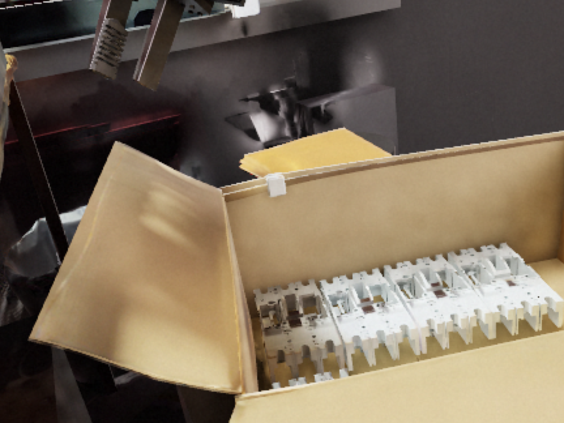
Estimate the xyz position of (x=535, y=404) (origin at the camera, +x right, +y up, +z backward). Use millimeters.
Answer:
(132, -100, -274)

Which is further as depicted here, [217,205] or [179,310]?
[217,205]

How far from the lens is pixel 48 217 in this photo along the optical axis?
3.332 ft

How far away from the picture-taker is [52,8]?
0.998 meters

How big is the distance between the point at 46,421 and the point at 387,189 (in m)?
0.531

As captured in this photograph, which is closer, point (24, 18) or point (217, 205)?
point (217, 205)

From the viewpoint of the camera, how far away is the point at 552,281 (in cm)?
63.9

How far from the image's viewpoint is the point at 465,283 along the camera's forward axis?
582 millimetres

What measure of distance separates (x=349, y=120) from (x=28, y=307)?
886mm

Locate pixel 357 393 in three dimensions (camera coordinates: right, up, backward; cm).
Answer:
(4.2, -10.2, -29.8)

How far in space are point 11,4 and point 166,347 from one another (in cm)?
190.0

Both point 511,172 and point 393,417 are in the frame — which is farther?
point 511,172

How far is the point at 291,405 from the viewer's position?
0.297 meters

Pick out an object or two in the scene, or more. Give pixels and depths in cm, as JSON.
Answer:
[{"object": "plastic cover", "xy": [371, 329], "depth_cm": 53.7}]

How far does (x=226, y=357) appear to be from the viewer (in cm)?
32.8

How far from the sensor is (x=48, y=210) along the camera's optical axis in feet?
3.318

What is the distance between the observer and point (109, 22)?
38.4 centimetres

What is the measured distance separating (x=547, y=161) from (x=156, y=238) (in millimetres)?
464
